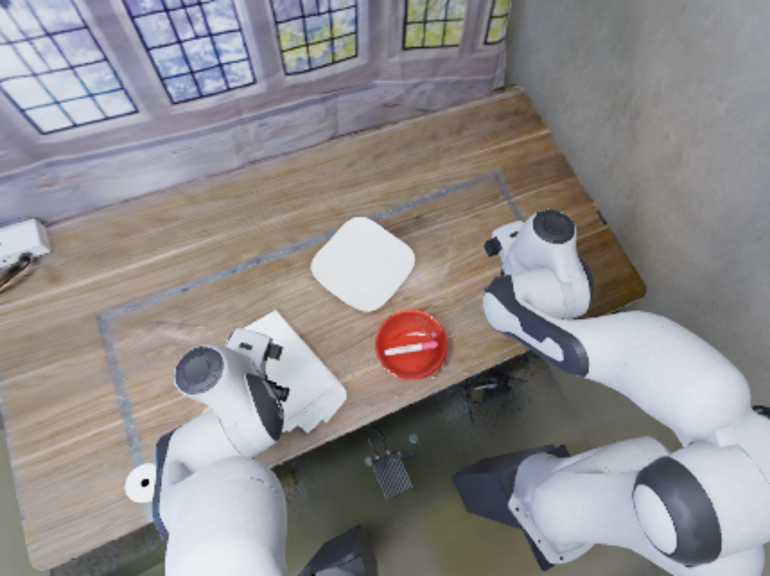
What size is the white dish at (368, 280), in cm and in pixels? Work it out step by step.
True span ≈ 21.4 cm
Opposite edges: (337, 297), (387, 231)
Span in the image = √((387 − 337)² + (297 − 231)²) = 83 px
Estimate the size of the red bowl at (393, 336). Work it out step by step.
True span ≈ 16.6 cm
Opposite edges: (411, 308), (411, 379)
Span in the image = 379 − 308 = 71 px
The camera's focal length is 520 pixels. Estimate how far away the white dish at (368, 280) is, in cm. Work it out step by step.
Depth = focal length × true span / span in the image = 520 × 21.4 / 83 = 134.1 cm
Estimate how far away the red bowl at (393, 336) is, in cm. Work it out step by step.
Depth = focal length × true span / span in the image = 520 × 16.6 / 71 = 121.6 cm
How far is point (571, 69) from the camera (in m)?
1.38
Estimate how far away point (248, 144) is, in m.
1.30
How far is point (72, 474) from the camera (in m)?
1.06
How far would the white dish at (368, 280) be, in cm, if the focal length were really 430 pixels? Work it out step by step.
Depth = focal length × true span / span in the image = 430 × 21.4 / 83 = 110.9 cm
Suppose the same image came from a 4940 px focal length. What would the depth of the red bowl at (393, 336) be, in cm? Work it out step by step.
Depth = focal length × true span / span in the image = 4940 × 16.6 / 71 = 1155.0 cm
